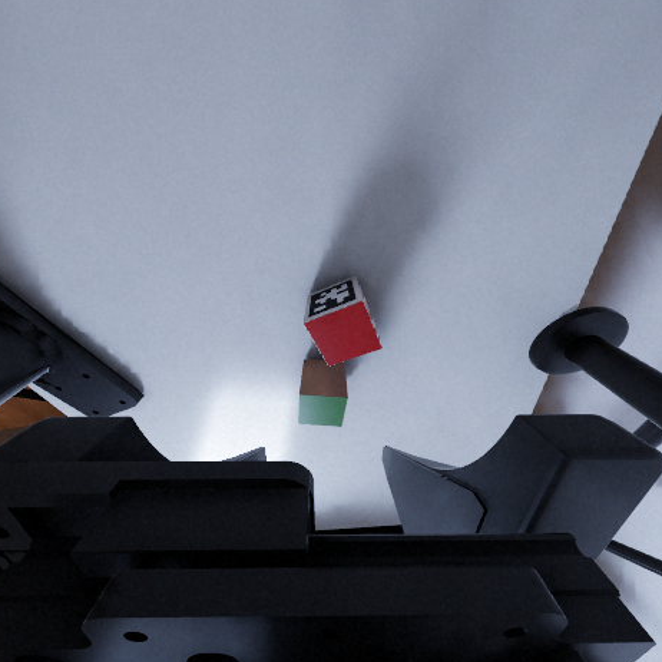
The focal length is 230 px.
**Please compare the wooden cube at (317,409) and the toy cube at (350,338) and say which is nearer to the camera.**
the toy cube

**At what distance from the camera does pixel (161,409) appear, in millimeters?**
251 mm

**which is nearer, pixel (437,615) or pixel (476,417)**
pixel (437,615)

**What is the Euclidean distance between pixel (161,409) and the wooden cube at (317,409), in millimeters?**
192 mm

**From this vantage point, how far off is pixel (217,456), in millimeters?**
309 mm

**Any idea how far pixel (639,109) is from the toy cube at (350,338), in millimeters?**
195 mm

